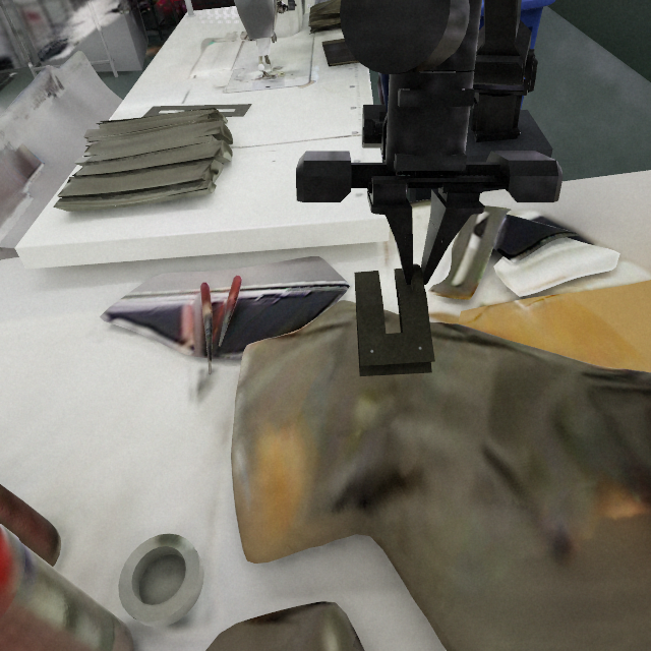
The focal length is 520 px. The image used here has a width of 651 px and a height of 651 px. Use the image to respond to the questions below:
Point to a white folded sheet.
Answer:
[518, 278]

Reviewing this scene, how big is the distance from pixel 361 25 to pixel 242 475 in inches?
13.60

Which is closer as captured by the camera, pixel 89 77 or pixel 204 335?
pixel 204 335

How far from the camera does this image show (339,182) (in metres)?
0.363

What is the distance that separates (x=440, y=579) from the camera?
352mm

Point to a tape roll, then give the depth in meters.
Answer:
(164,592), 0.423 meters

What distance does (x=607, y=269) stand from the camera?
2.021 ft

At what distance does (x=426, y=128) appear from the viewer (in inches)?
13.76

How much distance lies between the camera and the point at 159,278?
27.77 inches

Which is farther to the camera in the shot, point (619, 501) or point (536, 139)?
point (536, 139)

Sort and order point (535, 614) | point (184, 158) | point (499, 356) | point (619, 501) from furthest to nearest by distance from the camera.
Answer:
1. point (184, 158)
2. point (499, 356)
3. point (619, 501)
4. point (535, 614)

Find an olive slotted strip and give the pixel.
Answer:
(371,341)

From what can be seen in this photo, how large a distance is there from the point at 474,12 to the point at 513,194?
0.385 ft

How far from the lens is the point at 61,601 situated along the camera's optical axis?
314mm

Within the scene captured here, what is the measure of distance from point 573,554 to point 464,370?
0.181 m

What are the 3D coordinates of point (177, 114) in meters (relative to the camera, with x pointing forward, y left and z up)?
(0.898, 0.253, 0.361)

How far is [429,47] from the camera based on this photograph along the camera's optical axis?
10.35 inches

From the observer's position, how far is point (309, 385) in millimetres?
504

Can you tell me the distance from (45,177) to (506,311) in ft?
3.935

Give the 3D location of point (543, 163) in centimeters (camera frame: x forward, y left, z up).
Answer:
(36.3, -15.1, 11.2)
